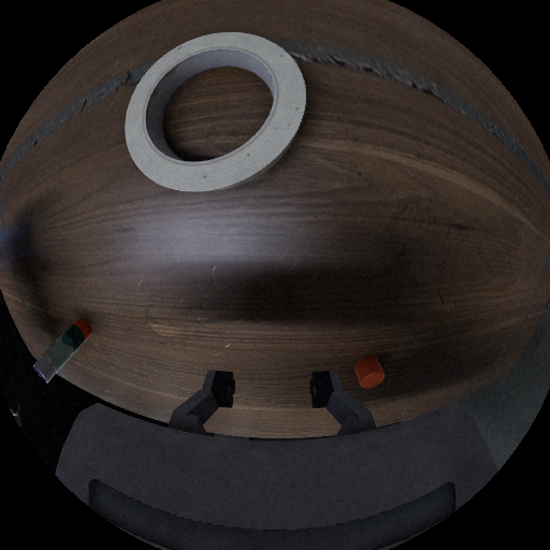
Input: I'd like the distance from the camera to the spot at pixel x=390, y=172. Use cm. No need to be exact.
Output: About 12cm.
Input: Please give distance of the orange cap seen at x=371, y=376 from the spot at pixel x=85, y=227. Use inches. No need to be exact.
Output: About 12in.
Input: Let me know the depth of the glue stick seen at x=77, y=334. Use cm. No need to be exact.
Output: About 15cm.
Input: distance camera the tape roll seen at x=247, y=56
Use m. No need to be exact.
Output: About 0.07m.
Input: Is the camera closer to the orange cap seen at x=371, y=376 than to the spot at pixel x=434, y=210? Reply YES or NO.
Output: NO.
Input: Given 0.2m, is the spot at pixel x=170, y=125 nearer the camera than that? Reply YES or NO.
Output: YES.
